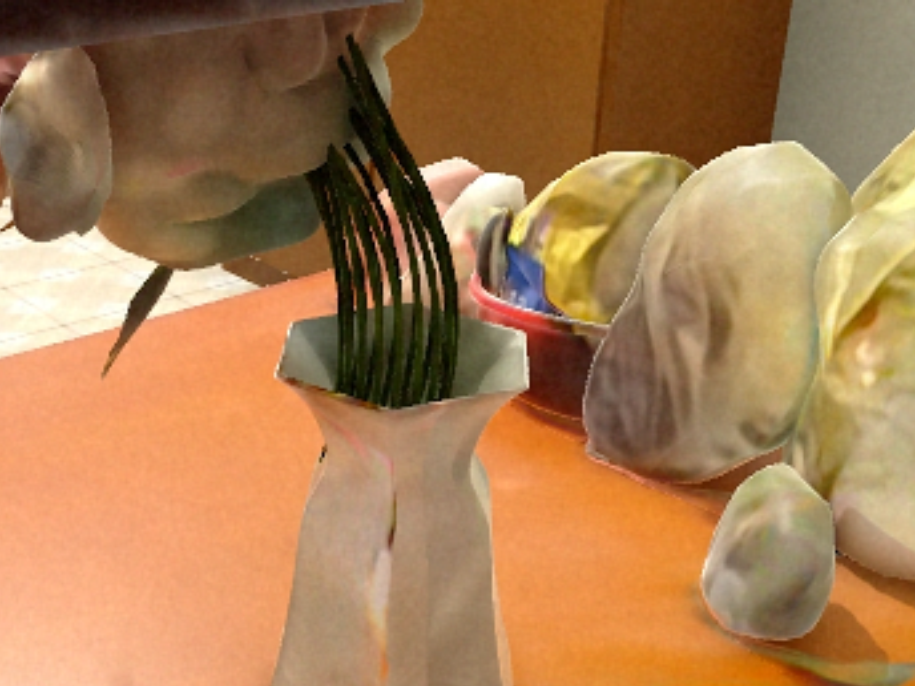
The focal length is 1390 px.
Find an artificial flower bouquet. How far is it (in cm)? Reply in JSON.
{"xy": [176, 123], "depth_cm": 45.0}
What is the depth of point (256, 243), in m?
0.535
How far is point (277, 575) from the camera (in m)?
0.690
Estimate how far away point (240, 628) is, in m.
0.649
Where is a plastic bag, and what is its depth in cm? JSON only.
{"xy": [735, 277], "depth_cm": 72.3}
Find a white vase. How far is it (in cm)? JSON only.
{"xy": [389, 578], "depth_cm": 51.7}
